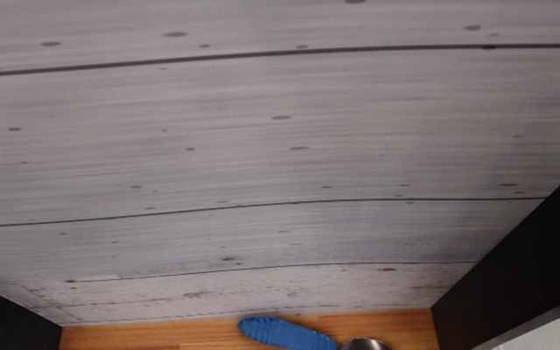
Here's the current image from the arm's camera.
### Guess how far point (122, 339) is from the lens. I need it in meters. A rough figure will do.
About 0.38 meters

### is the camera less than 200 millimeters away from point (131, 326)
No

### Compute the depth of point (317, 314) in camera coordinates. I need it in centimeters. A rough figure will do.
About 39 centimeters

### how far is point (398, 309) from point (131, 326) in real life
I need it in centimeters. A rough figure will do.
About 24 centimeters

